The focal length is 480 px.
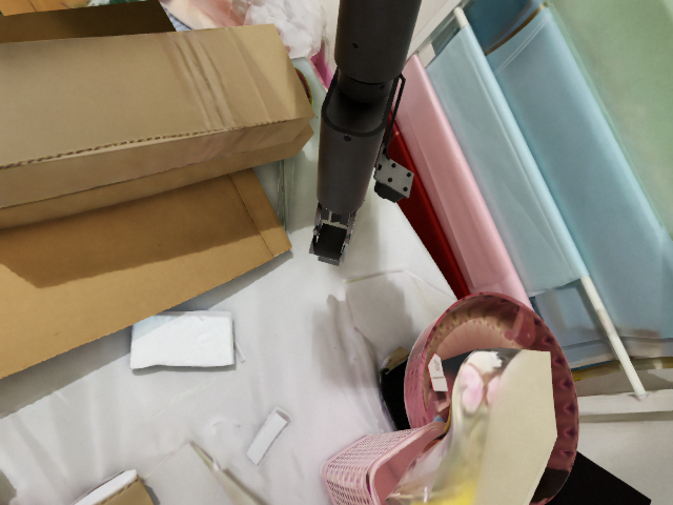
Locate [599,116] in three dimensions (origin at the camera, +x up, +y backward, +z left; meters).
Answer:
(0.210, -0.736, -0.406)

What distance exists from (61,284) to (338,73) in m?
0.293

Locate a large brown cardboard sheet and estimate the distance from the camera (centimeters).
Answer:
[206,228], 49.8 centimeters

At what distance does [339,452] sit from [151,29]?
1.672 ft

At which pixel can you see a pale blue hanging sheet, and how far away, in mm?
(535,226), 895 mm

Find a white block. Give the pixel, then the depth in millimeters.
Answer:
(158, 330), 454 millimeters

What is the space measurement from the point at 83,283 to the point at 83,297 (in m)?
0.012

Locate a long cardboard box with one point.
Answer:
(144, 126)

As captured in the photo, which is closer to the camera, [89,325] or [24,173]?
[24,173]

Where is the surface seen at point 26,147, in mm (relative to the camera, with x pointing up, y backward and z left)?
(73, -331, 215)

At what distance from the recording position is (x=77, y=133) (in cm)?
35.0

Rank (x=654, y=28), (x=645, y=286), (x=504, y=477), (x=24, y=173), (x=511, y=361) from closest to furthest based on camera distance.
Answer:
(x=24, y=173) < (x=504, y=477) < (x=511, y=361) < (x=654, y=28) < (x=645, y=286)

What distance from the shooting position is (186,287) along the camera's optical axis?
18.35 inches

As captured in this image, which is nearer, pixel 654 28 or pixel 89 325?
pixel 89 325

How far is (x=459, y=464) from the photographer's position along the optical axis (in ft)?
1.294

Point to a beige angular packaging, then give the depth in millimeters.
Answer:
[501, 388], 383 millimeters

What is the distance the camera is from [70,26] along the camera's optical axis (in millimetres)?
493

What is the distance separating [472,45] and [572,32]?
18.4cm

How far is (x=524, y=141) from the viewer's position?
87.3 centimetres

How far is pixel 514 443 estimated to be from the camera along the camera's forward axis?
14.39 inches

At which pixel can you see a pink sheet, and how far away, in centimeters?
(463, 205), 102.6 centimeters

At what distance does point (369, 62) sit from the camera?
0.285m

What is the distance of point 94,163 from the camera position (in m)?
0.363
